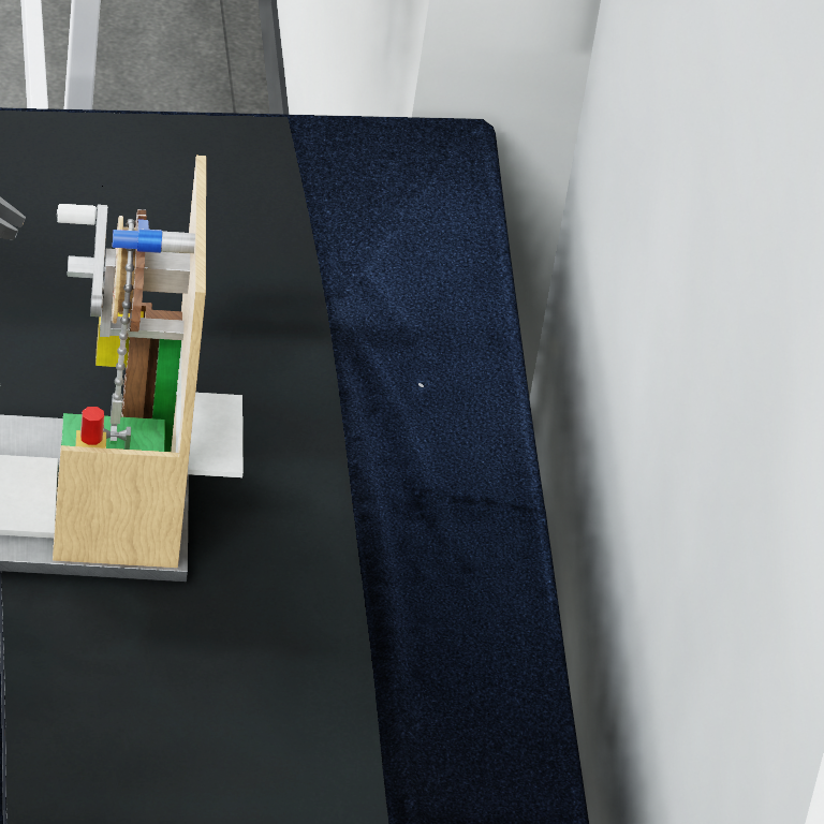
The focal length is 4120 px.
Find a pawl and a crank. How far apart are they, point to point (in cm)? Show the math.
Pawl: at (148, 244), depth ≈ 321.3 cm
Crank: at (89, 214), depth ≈ 326.8 cm
Offset in the image plane ≈ 5.5 cm
Depth offset = 326.8 - 321.3 = 5.5 cm
Straight-line distance = sqrt(offset in the image plane^2 + depth offset^2) = sqrt(5.5^2 + 5.5^2) = 7.8 cm
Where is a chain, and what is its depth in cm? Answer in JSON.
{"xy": [115, 412], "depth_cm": 332.5}
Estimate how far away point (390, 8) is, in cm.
407.4
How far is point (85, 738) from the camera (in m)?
3.21
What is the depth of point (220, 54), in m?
5.14
